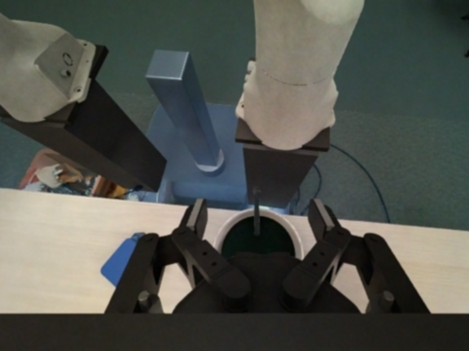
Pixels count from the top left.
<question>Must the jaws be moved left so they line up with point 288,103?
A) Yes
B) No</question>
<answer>B)</answer>
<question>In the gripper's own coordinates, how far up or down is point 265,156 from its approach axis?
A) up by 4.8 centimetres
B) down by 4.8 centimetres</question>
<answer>B)</answer>
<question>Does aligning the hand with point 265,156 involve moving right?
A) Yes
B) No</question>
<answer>A)</answer>
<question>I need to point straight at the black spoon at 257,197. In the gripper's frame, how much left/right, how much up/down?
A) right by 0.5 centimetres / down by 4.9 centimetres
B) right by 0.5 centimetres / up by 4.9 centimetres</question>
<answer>A)</answer>
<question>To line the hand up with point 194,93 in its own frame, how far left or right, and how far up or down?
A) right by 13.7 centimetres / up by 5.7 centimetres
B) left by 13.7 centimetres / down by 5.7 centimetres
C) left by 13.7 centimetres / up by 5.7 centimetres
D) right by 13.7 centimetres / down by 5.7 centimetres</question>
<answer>C)</answer>
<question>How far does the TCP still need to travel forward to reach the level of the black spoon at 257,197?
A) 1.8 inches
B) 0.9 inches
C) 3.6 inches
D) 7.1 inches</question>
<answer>C)</answer>
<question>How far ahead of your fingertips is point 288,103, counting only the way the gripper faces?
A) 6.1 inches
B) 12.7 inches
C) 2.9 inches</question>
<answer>A)</answer>
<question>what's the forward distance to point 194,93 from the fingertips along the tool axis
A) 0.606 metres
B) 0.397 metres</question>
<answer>B)</answer>
